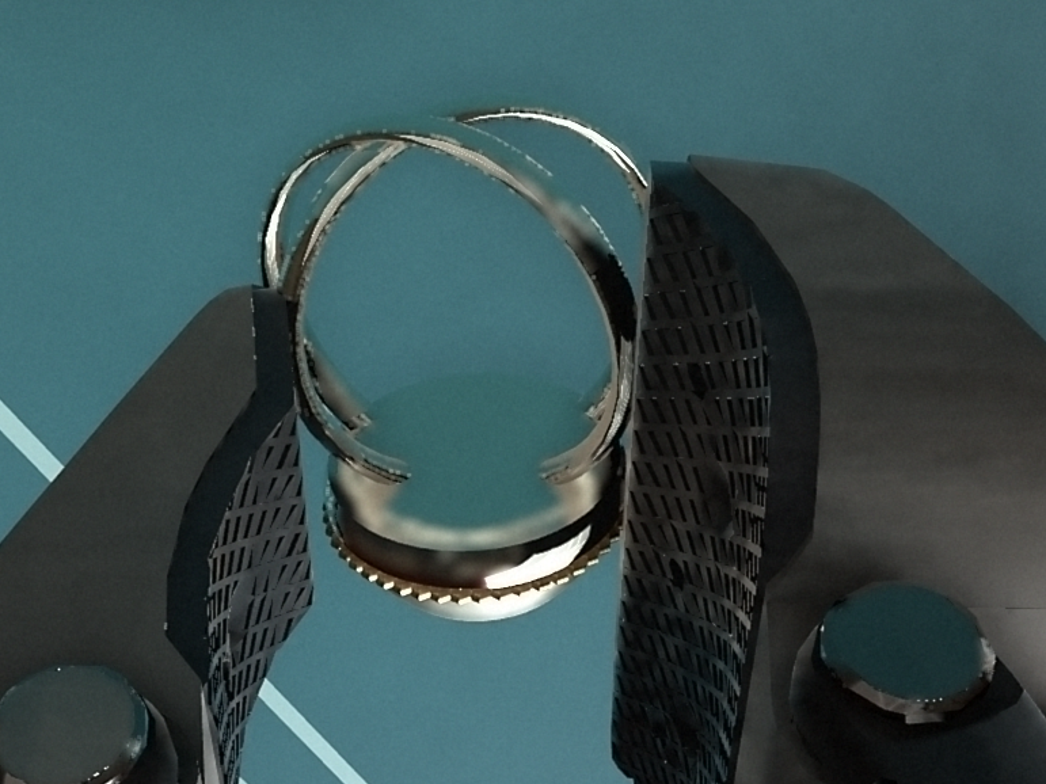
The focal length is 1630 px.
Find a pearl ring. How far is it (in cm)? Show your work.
Position in the image: (476, 479)
Endpoints: (425, 611), (460, 96)
Span in pixels = √((460 - 425)² + (611 - 96)²) = 516 px
Actual span ≈ 3.9 cm
Distance from the camera = focal length × actual span / span in pixels = 1630 × 3.9 / 516 = 12.3 cm
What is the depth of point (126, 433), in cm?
10.7
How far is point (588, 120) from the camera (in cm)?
12.2
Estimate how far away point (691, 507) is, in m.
0.106
